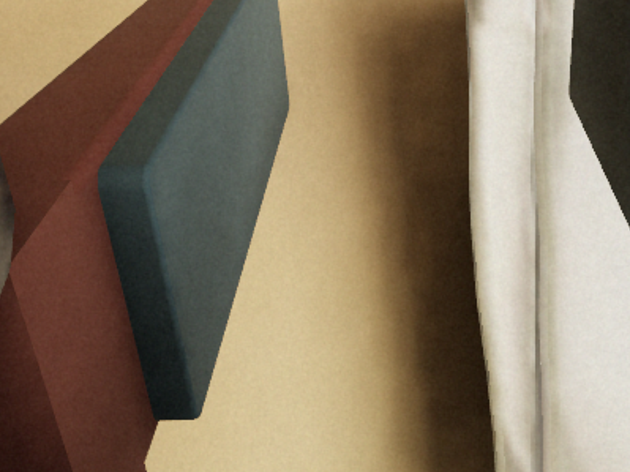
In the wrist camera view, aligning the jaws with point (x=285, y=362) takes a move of 1.2 inches left and 3.7 inches down.
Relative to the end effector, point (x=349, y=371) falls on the left.
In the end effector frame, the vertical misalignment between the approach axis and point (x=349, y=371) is 3.9 inches down.
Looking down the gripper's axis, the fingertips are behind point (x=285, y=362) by 2.1 inches.
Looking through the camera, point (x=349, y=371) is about 8.0 inches away.
